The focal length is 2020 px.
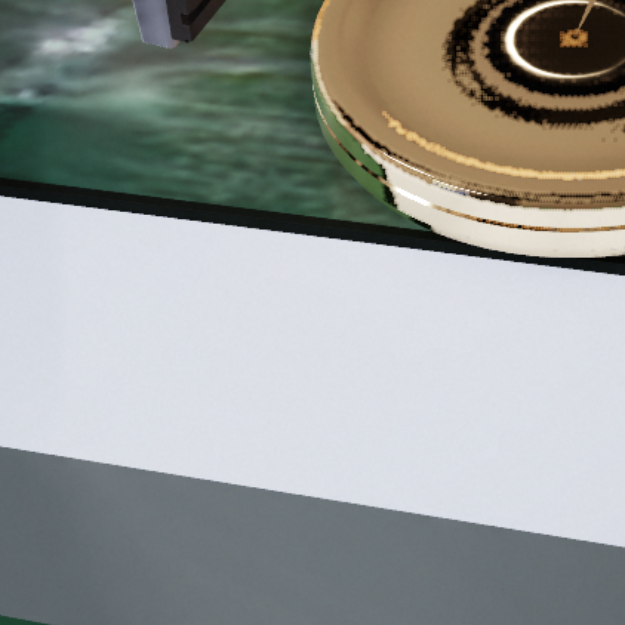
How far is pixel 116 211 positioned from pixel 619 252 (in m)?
0.07

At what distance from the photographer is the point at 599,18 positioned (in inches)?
11.32

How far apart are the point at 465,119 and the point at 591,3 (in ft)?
0.10

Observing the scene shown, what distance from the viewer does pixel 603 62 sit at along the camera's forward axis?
0.28 m

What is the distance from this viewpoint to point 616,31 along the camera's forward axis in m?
0.28

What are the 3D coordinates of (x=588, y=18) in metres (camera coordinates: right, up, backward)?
(0.039, 0.041, -0.288)

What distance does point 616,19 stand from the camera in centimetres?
28.7

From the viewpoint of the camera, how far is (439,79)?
28.1 centimetres

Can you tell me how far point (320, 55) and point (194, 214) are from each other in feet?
0.09

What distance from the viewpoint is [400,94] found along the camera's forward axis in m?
0.28

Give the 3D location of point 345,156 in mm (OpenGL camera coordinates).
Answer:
(5, 21, -277)

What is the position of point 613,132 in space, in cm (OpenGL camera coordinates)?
(4.0, 2.4, -27.0)

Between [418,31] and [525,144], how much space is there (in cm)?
2.9

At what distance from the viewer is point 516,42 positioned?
0.936ft

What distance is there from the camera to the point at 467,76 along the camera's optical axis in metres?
0.28

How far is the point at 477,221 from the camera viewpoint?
0.26 meters
